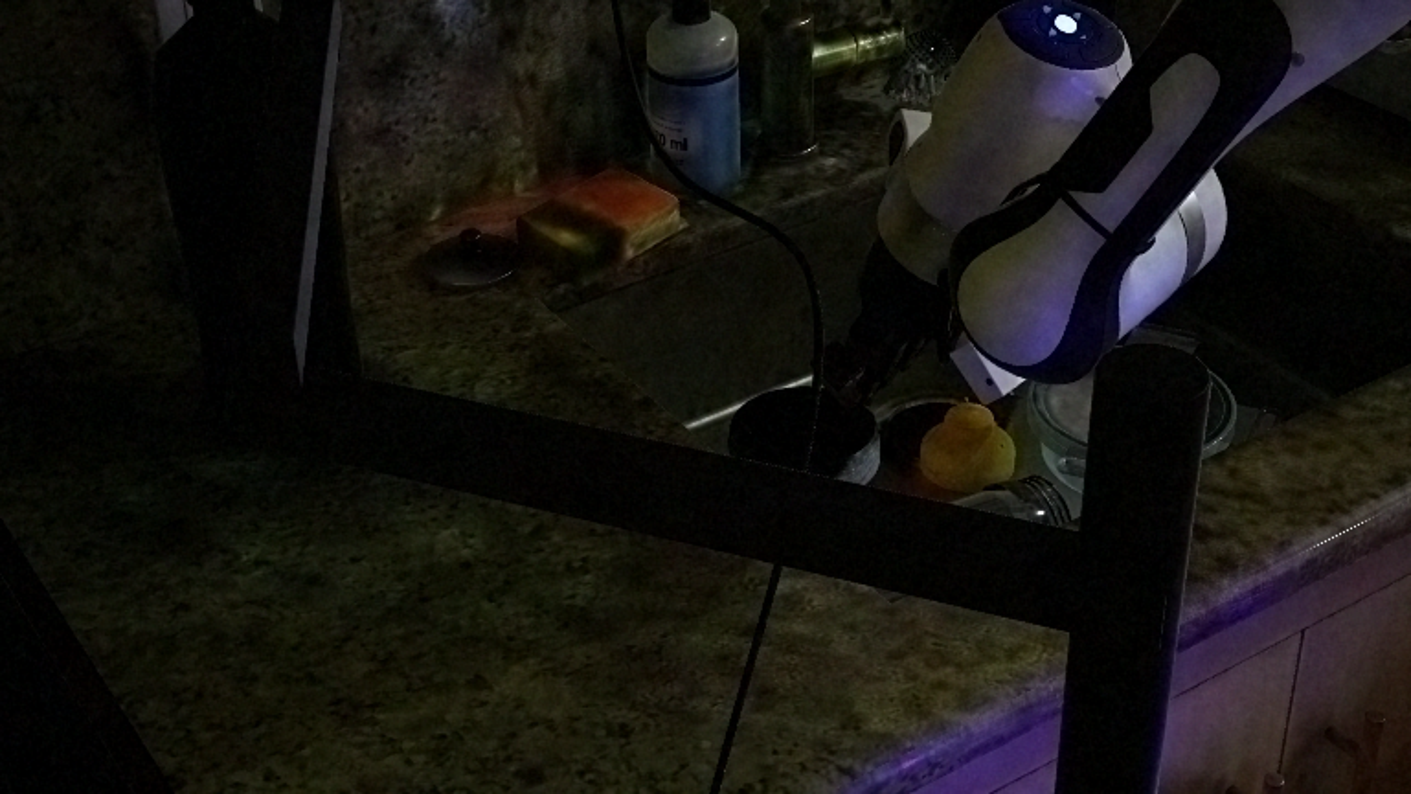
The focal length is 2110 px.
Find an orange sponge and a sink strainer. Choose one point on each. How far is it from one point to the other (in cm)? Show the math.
Orange sponge: pixel (625, 214), depth ≈ 143.6 cm
Sink strainer: pixel (480, 261), depth ≈ 141.5 cm
Difference in the image plane ≈ 10.2 cm
Depth difference = 143.6 − 141.5 = 2.1 cm
Straight-line distance = √(difference in the image plane² + depth difference²) = √(10.2² + 2.1²) = 10.4 cm
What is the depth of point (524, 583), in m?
1.151
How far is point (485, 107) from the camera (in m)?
1.471
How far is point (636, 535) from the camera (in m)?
1.184
